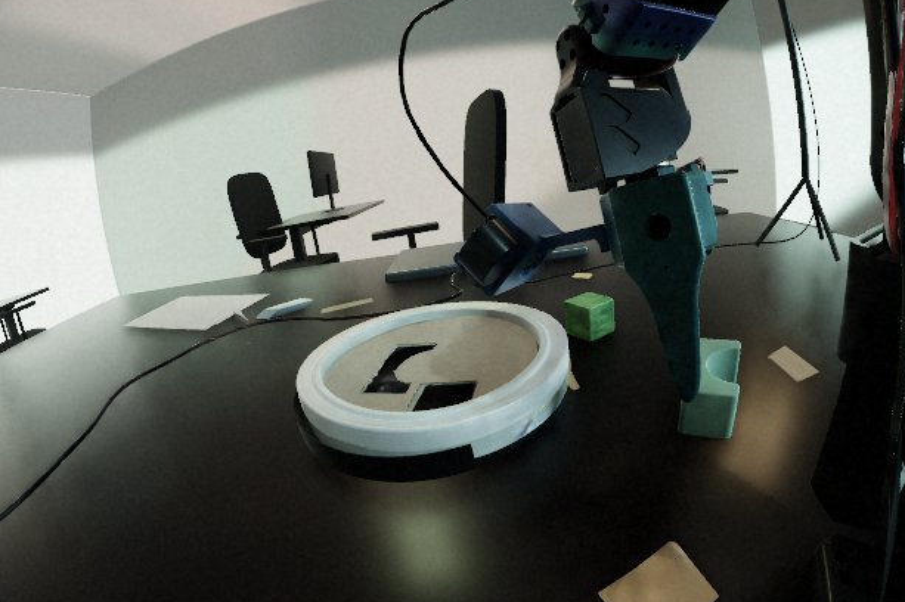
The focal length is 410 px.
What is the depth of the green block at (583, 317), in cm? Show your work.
True span ≈ 3.9 cm
Edges: (565, 317), (613, 317)
Apparent span = 613 - 565 = 48 px
Depth = focal length * true span / apparent span = 410 * 3.9 / 48 = 33.3 cm
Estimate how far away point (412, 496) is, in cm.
16.8
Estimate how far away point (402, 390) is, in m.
0.27
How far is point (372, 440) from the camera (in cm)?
17.6
